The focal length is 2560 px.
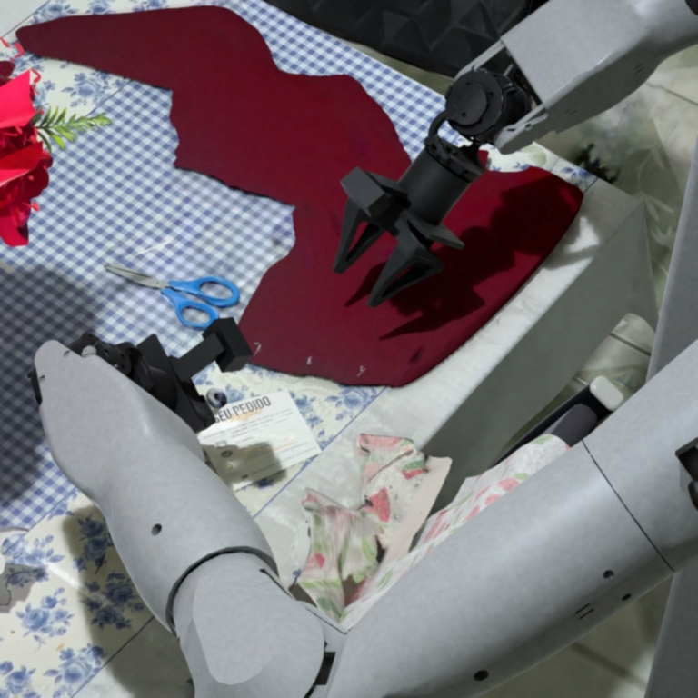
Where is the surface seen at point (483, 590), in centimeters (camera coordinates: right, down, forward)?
(9.3, 16.6, 176.6)

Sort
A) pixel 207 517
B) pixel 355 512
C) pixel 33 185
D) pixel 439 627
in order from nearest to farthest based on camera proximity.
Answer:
pixel 439 627 < pixel 207 517 < pixel 33 185 < pixel 355 512

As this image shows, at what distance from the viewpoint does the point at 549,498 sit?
5.816 feet

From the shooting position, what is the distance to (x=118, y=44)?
109.98 inches

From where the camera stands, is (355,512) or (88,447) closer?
(88,447)

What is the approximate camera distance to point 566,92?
238.5 centimetres

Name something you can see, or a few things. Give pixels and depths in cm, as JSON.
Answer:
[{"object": "white printed card", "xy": [264, 433], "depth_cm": 246.8}, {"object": "red artificial flowers", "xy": [19, 159], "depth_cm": 216.1}, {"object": "blue handled scissors", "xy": [130, 274], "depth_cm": 258.8}]

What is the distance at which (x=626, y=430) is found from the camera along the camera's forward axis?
1.773 m

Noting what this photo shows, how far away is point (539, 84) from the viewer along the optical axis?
2394 mm

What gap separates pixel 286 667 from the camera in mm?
1812

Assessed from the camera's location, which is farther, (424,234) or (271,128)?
(271,128)

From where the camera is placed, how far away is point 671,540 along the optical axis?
5.772 feet

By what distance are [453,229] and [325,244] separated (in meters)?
0.134

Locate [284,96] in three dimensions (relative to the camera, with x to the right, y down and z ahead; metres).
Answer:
(-0.070, -0.271, 2.752)

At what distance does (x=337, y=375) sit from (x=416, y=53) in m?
0.593

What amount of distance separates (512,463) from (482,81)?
1.232ft

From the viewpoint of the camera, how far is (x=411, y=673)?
178.1cm

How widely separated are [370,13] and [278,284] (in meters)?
0.517
